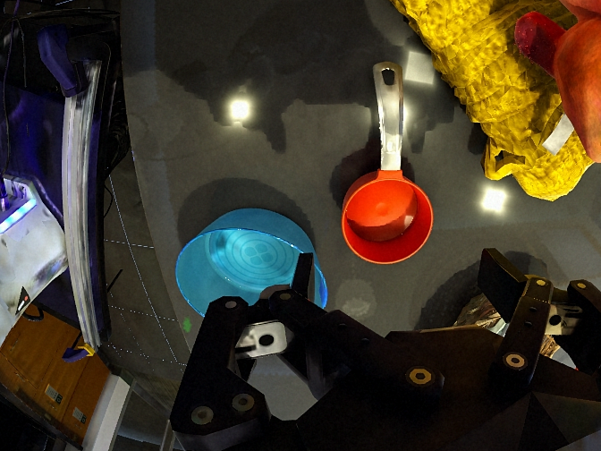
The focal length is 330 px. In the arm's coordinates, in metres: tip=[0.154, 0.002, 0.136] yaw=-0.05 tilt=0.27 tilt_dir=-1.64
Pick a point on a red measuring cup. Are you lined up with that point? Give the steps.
Red measuring cup: pixel (381, 229)
Spot straight below the gripper: (378, 181)
Offset right in the image ≈ 0.003 m
Offset up in the image ≈ -0.037 m
Image right, in the arm's axes = (cos(yaw), sin(yaw)) = (cos(-0.05), sin(-0.05)) = (0.999, -0.050)
Image up, in the arm's axes = (-sin(yaw), cos(yaw)) = (0.050, 0.999)
Move = offset right × image right + offset up × image up = 0.003 × (0.999, -0.050) + (-0.037) × (0.050, 0.999) = (0.001, -0.037) m
Target = tip + move = (0.154, 0.002) + (0.001, -0.037) = (0.155, -0.035) m
Length of the move = √(0.001² + (-0.037)²) = 0.037 m
Lined up (within 0.02 m)? 0.037 ≥ 0.02, so no
